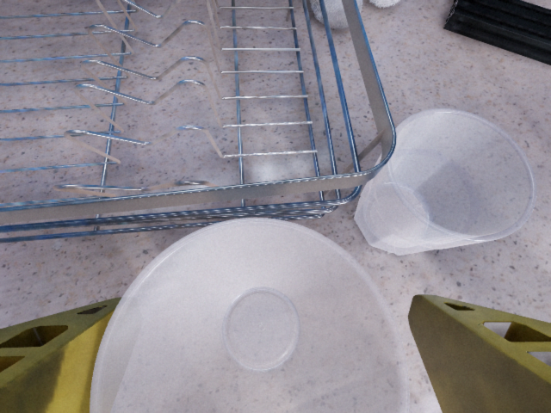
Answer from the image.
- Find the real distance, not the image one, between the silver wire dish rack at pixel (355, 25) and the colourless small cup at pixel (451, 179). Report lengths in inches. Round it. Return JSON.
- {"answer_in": 5}
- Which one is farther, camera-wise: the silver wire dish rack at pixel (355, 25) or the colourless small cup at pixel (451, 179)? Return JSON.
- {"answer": "colourless small cup"}
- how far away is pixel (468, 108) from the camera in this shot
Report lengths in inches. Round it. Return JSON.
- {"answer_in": 11}
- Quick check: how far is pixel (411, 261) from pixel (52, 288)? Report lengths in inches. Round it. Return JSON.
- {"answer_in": 11}
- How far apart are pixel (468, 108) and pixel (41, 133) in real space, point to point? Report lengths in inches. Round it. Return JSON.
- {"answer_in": 17}
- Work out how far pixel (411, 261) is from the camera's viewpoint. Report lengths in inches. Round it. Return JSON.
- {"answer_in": 9}
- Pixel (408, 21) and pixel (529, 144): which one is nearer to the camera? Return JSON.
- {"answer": "pixel (529, 144)"}
